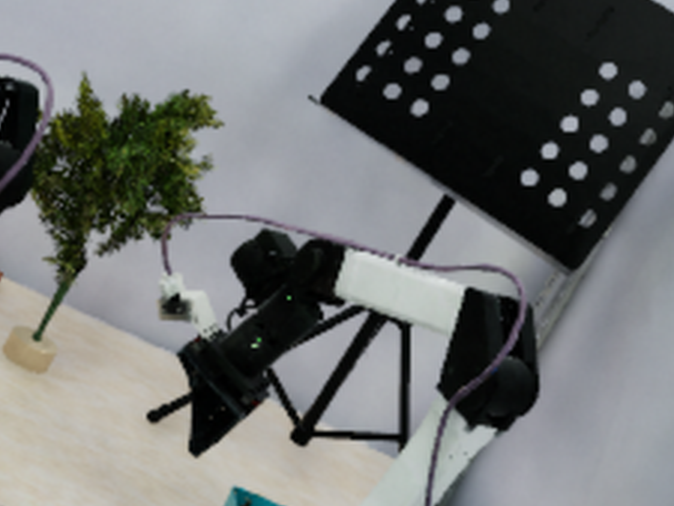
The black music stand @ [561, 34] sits 11 feet from the camera.
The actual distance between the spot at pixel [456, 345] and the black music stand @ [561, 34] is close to 2 feet.
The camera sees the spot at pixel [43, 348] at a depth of 11 feet.
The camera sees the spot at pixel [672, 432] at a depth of 10 feet.
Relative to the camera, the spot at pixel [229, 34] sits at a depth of 11 feet.
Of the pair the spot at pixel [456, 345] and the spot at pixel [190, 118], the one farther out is the spot at pixel [190, 118].
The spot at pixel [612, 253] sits 12 feet from the camera.
